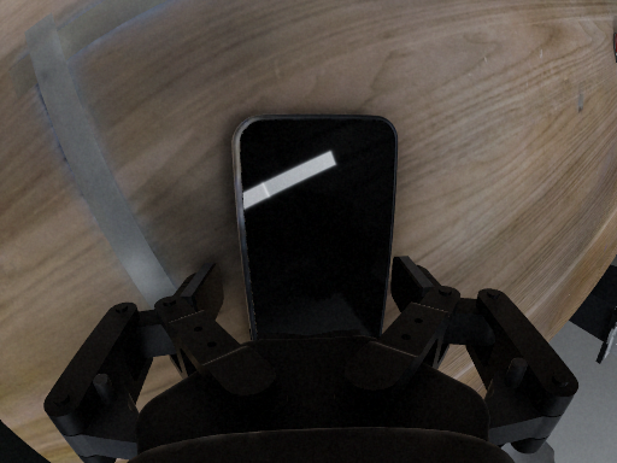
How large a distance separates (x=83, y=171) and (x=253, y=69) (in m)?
0.09

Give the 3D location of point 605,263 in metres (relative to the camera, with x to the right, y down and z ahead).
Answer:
(0.482, 0.052, 0.330)

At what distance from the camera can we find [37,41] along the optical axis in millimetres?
86

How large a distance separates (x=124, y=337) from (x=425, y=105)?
0.18 metres

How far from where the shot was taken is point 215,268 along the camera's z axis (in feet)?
0.46

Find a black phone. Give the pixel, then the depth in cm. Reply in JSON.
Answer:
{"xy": [345, 160], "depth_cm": 13.7}

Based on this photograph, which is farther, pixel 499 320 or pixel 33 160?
pixel 33 160

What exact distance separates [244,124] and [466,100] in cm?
14.0

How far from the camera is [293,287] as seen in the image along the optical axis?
0.15 meters

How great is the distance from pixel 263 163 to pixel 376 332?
0.395 feet

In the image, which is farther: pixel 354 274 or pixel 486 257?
pixel 486 257

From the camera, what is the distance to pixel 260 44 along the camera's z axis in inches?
4.85

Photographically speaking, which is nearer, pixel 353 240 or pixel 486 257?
pixel 353 240

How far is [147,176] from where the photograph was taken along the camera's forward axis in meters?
0.13

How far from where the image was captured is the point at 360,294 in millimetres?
164

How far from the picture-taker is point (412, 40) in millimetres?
143

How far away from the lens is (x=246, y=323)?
0.534 ft

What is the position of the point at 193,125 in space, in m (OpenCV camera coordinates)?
(-0.052, -0.047, 0.126)
